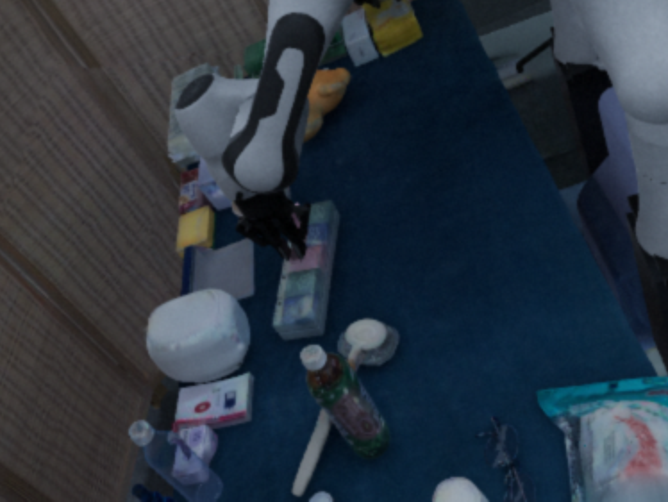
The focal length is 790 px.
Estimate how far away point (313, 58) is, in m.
0.908
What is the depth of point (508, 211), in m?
1.290
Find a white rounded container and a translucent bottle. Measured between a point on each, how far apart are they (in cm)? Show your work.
White rounded container: pixel (199, 340), depth ≈ 124.2 cm
Translucent bottle: pixel (174, 465), depth ≈ 107.9 cm
Gap across the image ≈ 15.2 cm
Depth gap = 124.2 - 107.9 = 16.3 cm
Total distance = sqrt(gap across the image^2 + depth gap^2) = sqrt(15.2^2 + 16.3^2) = 22.3 cm
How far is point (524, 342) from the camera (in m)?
1.113
